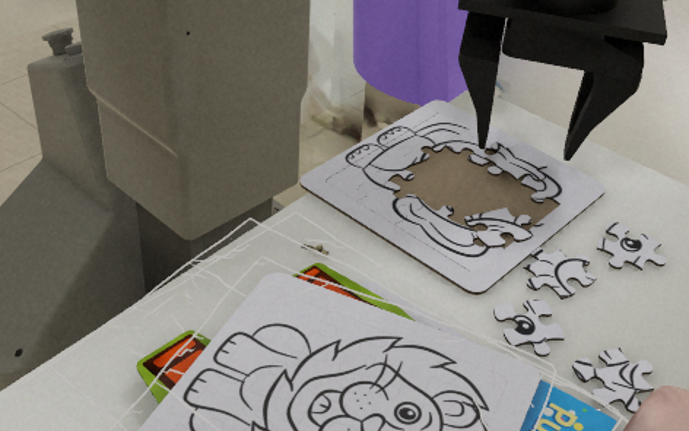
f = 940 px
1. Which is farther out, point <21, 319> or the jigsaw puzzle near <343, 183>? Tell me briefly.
Point <21, 319> is farther.
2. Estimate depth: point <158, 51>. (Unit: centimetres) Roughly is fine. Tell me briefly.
Maybe 88 centimetres.
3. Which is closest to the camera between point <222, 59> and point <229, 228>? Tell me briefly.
Point <222, 59>, by the look of it.
